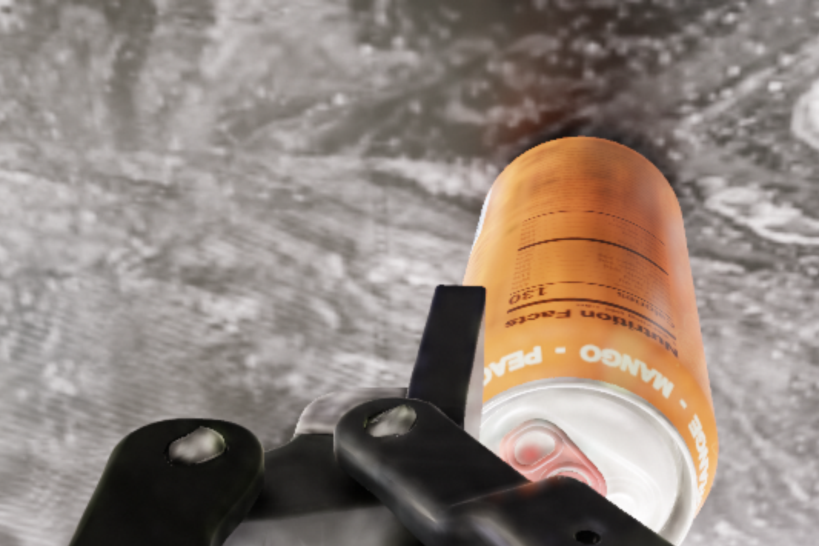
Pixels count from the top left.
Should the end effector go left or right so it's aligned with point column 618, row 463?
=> Left, no doubt.
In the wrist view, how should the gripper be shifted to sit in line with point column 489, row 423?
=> Go 4.8 centimeters to the left and 4.5 centimeters down.
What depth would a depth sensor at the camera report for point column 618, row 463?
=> That's 24.1 centimeters.
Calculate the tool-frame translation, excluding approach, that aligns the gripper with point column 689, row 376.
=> 0.6 centimeters to the left and 3.9 centimeters down to line up with point column 689, row 376.
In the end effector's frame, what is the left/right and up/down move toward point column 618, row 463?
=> Aligning the claw with point column 618, row 463 in the gripper's frame takes 2.1 centimeters to the left and 5.3 centimeters down.
